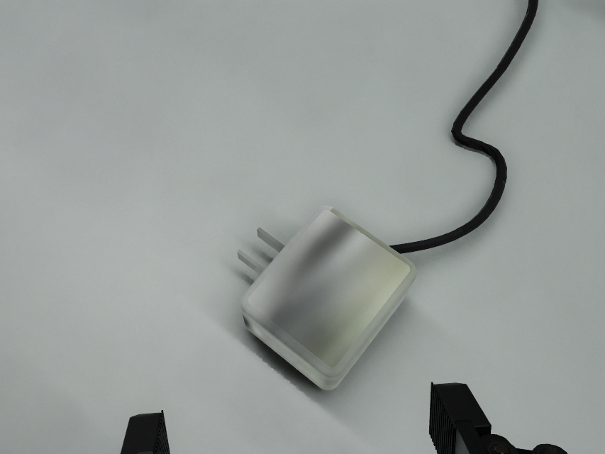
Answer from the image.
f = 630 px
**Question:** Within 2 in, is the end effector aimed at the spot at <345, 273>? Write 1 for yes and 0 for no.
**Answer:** 1

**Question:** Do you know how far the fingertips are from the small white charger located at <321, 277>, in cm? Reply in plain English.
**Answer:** The small white charger located at <321, 277> is located 7.3 cm from the end effector's fingertips.

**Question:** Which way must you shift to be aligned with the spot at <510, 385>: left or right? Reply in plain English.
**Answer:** The lateral correction needed for the spot at <510, 385> is to the right.

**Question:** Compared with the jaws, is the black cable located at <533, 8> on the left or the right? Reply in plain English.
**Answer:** Aligning the TCP with the black cable located at <533, 8> requires a shift to the right.

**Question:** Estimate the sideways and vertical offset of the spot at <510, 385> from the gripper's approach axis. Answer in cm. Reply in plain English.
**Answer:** To line the gripper up with the spot at <510, 385> in its own frame, it should move 9.0 cm right and 3.8 cm down.

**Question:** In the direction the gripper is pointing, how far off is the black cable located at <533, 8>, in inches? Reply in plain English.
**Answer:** Looking down the gripper's axis, the fingertips are behind the black cable located at <533, 8> by 7.1 in.

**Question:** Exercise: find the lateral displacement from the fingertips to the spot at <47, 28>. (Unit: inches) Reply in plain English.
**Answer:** The off-center distance of the spot at <47, 28> from the gripper centerline is 4.5 in left.

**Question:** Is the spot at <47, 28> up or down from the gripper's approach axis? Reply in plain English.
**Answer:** For pointing at the spot at <47, 28>, the required vertical shift in the end effector's frame is up.

